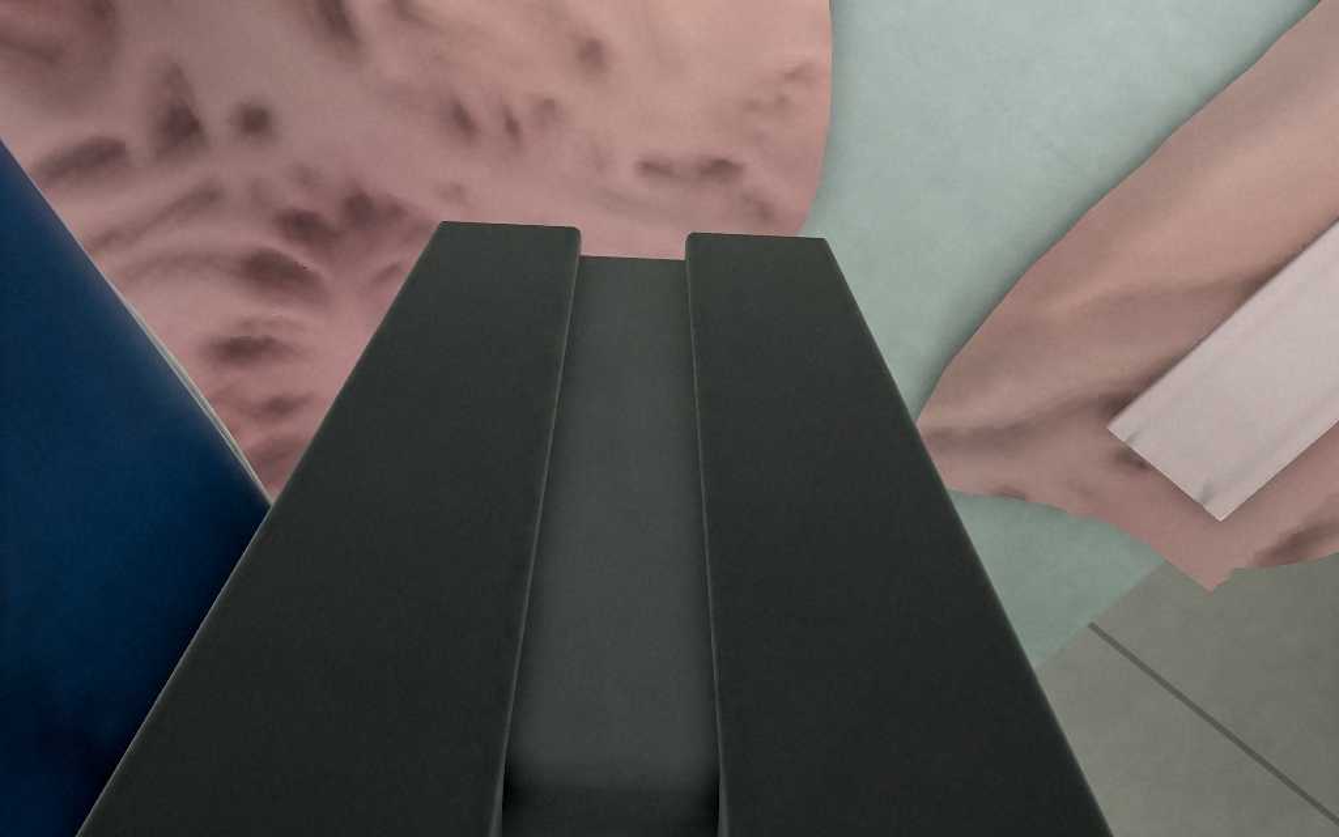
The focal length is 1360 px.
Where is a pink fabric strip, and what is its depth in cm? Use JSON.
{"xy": [1259, 390], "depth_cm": 28.2}
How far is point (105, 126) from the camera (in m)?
0.278
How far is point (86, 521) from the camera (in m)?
0.044
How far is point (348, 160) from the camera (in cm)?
28.3
